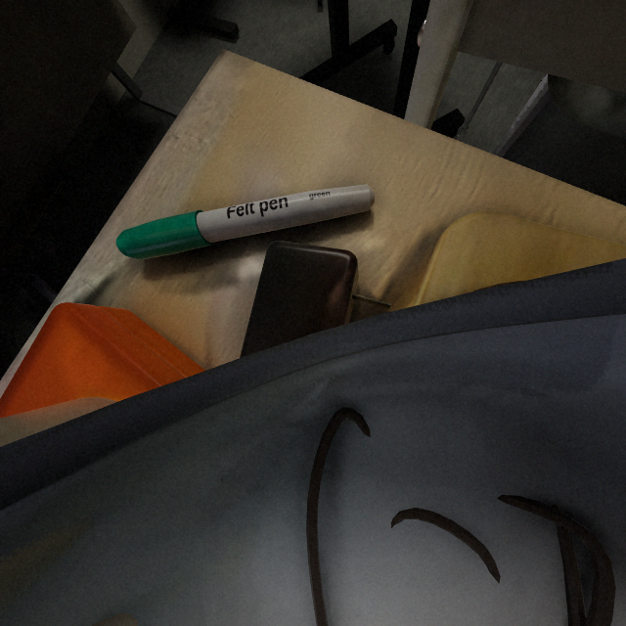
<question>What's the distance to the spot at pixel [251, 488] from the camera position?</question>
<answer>~7.0 centimeters</answer>
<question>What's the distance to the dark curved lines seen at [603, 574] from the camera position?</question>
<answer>~5.1 centimeters</answer>
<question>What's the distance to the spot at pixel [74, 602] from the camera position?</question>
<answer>~4.0 centimeters</answer>
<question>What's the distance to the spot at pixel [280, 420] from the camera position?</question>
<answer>~6.3 centimeters</answer>
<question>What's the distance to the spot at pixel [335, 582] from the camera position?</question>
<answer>~6.7 centimeters</answer>
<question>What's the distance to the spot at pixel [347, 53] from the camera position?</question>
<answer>~103.0 centimeters</answer>
